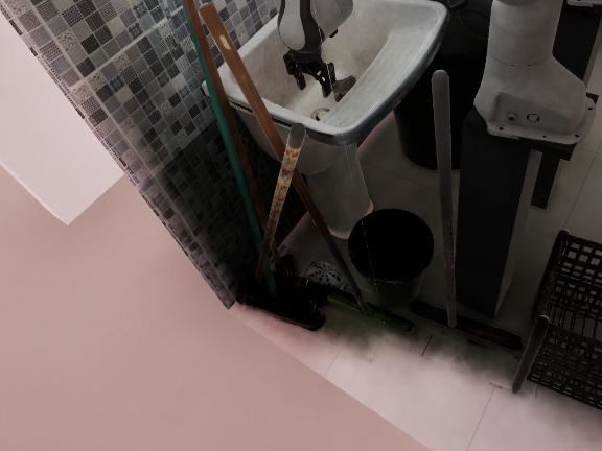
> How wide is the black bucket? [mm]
250 mm
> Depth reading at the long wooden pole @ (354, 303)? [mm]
1573 mm
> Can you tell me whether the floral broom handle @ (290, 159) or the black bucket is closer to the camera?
the floral broom handle
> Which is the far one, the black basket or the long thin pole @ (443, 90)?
the black basket
